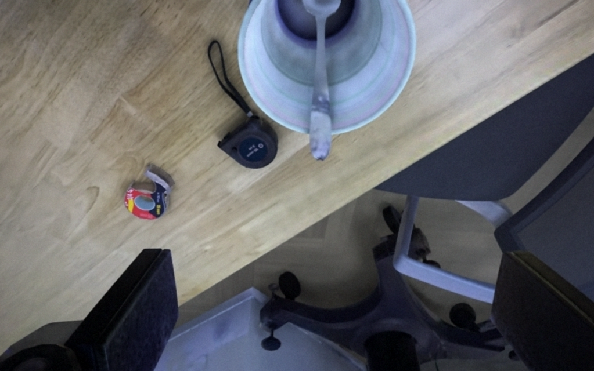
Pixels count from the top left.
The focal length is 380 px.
What's the depth of the tape dispenser at (x=160, y=187) in this frame?
Options: 162.4 centimetres | 30.7 centimetres | 53.5 centimetres | 93.2 centimetres
53.5 centimetres
From where this photo was taken, how far away is the tape measure at (x=250, y=142)?
Options: 80.3 centimetres | 47.3 centimetres | 27.8 centimetres | 136.4 centimetres
47.3 centimetres
How far is the metal utensil at (x=319, y=120) from where the picture was taken?
Options: 22.4 centimetres | 32.0 centimetres | 45.6 centimetres | 15.7 centimetres
22.4 centimetres
